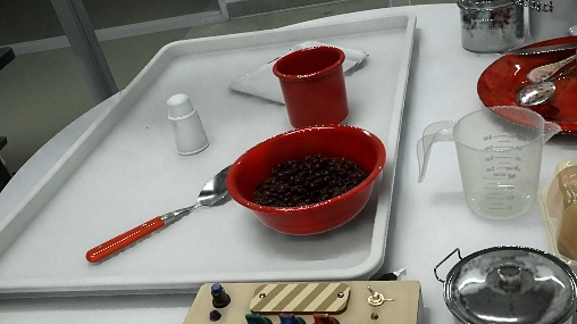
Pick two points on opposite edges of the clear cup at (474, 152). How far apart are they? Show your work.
Real size: about 11.1 cm
Opposite edges: (422, 134), (539, 174)
Size in pixels = sqrt((539 - 422)^2 + (174 - 134)^2) = 124 px
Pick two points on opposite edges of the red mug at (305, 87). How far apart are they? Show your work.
Real size: about 8.0 cm
Opposite edges: (281, 90), (345, 83)
Size in pixels = sqrt((345 - 281)^2 + (90 - 83)^2) = 64 px
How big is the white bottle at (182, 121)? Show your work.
Real size: about 7.7 cm
Opposite edges: (172, 96), (196, 154)
Size in pixels = sqrt((196 - 172)^2 + (154 - 96)^2) = 63 px
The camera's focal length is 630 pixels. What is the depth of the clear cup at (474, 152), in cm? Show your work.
Depth = focal length * real size / size in pixels = 630 * 11.1 / 124 = 56.4 cm
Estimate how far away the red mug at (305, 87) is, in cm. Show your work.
Depth = focal length * real size / size in pixels = 630 * 8.0 / 64 = 78.8 cm
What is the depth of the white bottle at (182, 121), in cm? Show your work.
Depth = focal length * real size / size in pixels = 630 * 7.7 / 63 = 77.0 cm
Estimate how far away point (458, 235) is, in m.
0.595
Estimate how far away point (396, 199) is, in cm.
66.2
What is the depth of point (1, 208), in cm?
81.2
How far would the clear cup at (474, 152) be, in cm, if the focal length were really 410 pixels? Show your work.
Depth = focal length * real size / size in pixels = 410 * 11.1 / 124 = 36.7 cm
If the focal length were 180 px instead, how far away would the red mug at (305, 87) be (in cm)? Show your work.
Depth = focal length * real size / size in pixels = 180 * 8.0 / 64 = 22.5 cm
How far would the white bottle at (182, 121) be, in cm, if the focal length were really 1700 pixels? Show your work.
Depth = focal length * real size / size in pixels = 1700 * 7.7 / 63 = 207.8 cm
